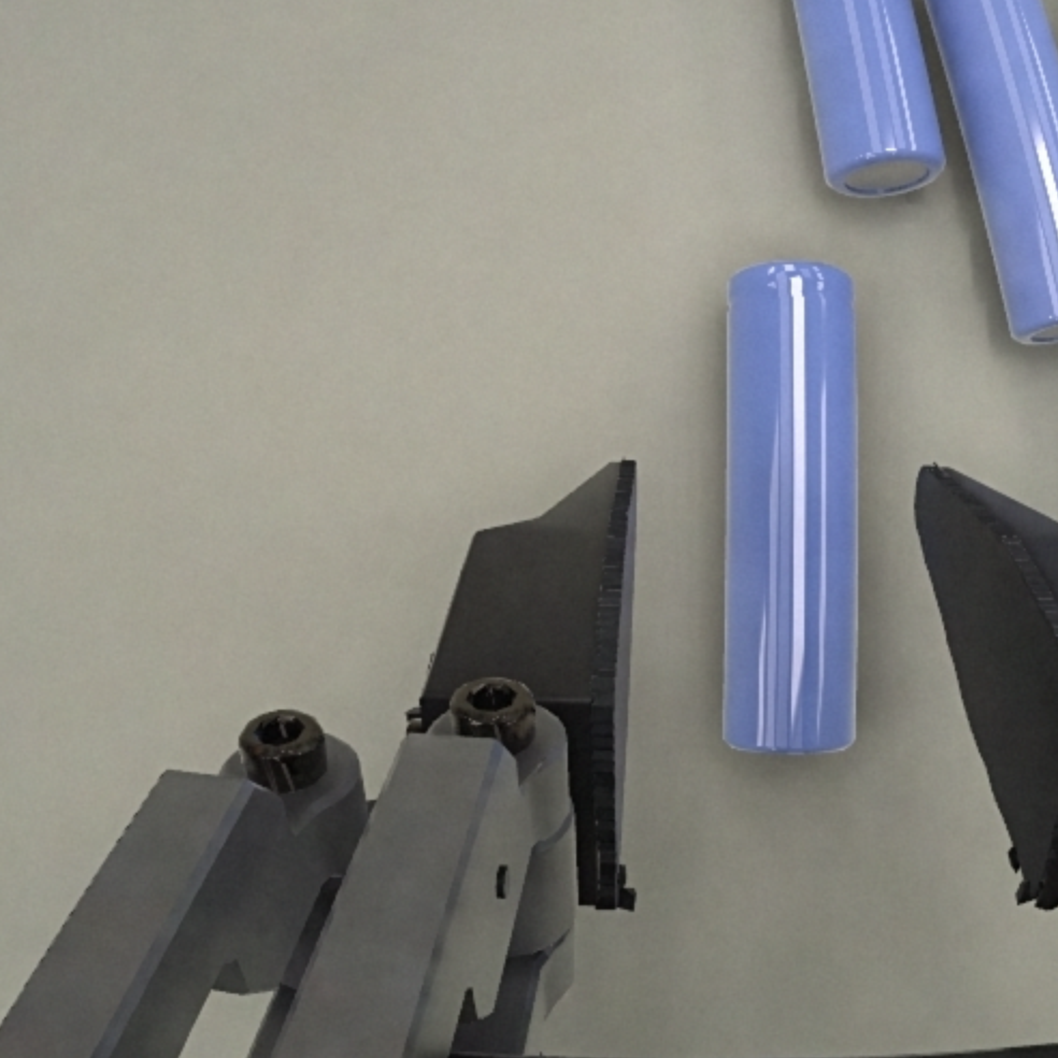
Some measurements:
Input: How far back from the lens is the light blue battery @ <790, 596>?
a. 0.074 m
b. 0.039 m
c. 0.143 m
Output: c
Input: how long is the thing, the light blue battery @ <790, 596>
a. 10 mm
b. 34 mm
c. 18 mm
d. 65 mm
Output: d
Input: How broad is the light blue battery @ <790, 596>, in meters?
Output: 0.017 m
